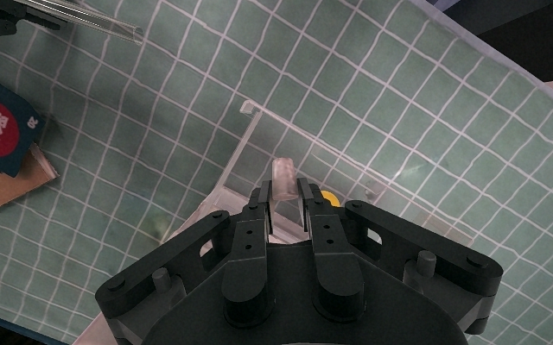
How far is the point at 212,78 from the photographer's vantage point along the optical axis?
26.5 cm

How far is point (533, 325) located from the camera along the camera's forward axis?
349 millimetres

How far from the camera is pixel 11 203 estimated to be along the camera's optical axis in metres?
0.31

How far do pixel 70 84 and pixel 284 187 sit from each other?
307 millimetres

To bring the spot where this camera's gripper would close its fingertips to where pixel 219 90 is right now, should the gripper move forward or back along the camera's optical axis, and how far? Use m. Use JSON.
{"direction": "forward", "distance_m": 0.114}

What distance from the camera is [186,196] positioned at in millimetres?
302

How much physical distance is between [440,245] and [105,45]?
0.36m

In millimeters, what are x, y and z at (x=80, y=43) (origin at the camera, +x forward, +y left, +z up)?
(258, 234, 154)

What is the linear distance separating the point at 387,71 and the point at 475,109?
123 mm

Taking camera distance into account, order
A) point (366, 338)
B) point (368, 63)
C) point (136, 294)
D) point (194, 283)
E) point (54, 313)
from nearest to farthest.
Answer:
point (366, 338)
point (136, 294)
point (194, 283)
point (368, 63)
point (54, 313)

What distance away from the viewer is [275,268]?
0.07m

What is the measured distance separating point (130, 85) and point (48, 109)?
11.6 cm

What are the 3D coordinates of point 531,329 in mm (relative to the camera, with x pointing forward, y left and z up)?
(351, -415, -255)

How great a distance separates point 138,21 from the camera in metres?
0.25

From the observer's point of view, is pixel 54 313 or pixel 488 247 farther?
pixel 54 313

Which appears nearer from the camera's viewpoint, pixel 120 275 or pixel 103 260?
pixel 120 275

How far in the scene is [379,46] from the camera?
0.25 m

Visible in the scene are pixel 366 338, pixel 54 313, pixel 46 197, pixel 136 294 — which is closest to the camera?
pixel 366 338

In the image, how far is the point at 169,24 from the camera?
251 mm

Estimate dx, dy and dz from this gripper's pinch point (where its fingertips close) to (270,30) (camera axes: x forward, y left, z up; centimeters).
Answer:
(9.8, 1.4, 18.2)

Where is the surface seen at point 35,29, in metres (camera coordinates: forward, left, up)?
(0.255, 0.284, 0.169)

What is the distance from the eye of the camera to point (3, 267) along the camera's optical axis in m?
0.33

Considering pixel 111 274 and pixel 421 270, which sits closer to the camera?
pixel 421 270

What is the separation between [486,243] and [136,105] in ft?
1.71

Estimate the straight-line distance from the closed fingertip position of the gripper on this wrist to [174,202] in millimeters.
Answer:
214

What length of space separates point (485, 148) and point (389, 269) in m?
0.30

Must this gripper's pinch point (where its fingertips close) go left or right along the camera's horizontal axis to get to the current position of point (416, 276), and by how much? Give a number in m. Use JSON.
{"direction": "right", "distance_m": 0.041}
